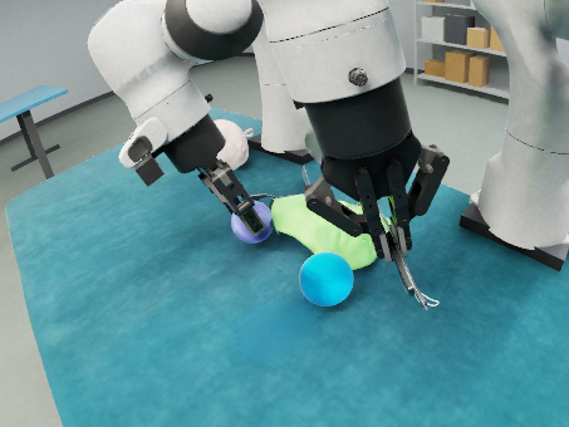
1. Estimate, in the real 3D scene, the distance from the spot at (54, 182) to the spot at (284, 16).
87.9 cm
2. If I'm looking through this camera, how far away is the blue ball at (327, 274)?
39.3 cm
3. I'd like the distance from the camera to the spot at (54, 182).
85.5 cm
